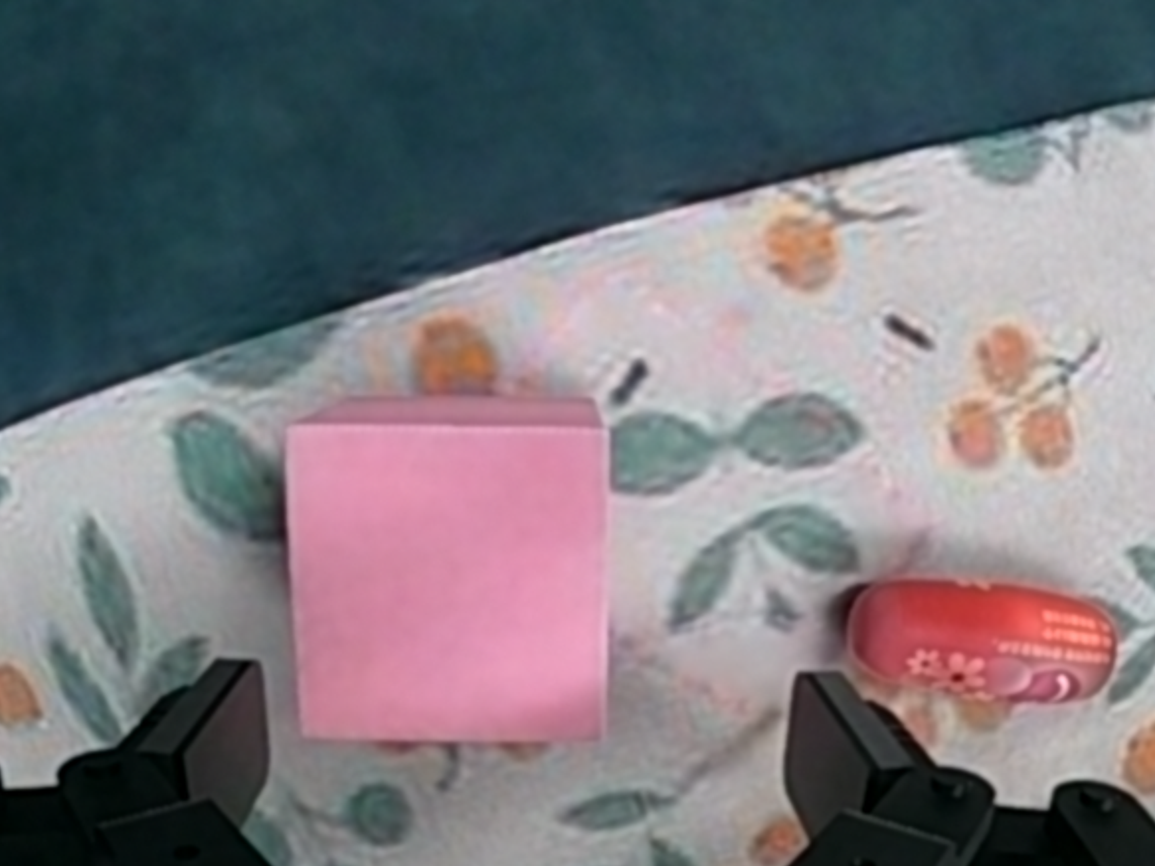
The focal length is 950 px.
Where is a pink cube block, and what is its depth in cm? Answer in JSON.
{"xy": [412, 590], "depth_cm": 19.7}
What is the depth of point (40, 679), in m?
0.269
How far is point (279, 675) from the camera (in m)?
0.268
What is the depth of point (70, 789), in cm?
9.5
